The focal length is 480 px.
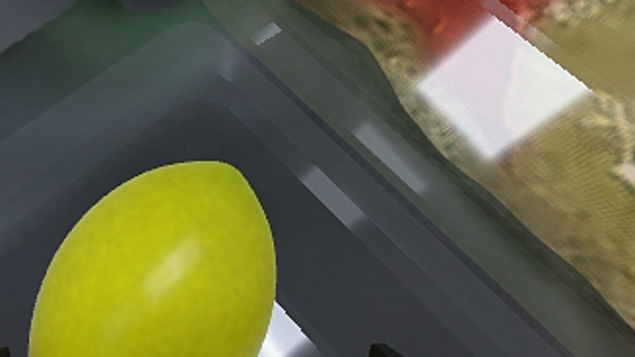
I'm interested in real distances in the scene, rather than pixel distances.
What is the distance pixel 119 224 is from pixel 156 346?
2.5 cm

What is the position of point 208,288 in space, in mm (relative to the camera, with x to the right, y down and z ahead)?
(-22, 22, 90)

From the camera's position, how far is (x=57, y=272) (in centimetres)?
9.1

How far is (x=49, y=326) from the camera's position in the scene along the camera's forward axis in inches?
3.41

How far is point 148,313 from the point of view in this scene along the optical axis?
8.5 cm

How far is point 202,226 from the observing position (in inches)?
3.70

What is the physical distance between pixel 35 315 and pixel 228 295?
0.143ft

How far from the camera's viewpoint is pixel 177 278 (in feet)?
0.288

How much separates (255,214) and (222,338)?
2.8 cm

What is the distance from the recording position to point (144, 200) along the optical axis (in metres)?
0.095

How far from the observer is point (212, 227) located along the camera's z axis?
0.095 metres

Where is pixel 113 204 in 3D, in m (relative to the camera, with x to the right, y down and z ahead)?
(-0.045, 0.006, 0.096)

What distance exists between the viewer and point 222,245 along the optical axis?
3.73 inches

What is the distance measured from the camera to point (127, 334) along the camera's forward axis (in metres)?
0.083

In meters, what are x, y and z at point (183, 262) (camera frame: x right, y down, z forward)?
(-0.027, 0.017, 0.089)
